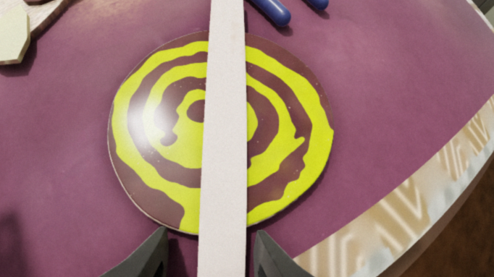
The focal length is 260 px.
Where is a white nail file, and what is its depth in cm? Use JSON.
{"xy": [227, 33], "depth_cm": 13.4}
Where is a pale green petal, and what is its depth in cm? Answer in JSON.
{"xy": [13, 38], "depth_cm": 13.4}
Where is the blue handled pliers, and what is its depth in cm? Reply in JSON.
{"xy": [268, 1], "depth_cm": 14.1}
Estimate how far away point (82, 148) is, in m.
0.13
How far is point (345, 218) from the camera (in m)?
0.12
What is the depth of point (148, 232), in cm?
11.7
